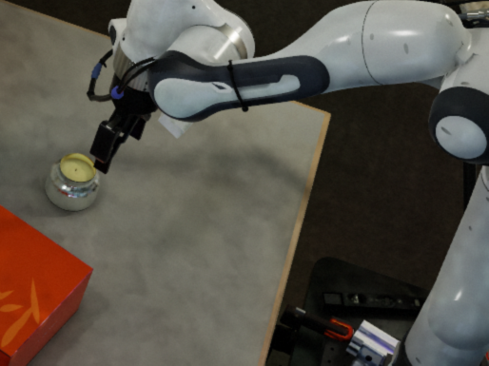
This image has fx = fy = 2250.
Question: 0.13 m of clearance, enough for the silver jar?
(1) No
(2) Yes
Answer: (2) Yes

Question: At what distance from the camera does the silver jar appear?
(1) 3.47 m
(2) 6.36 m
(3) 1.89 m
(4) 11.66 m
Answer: (1) 3.47 m

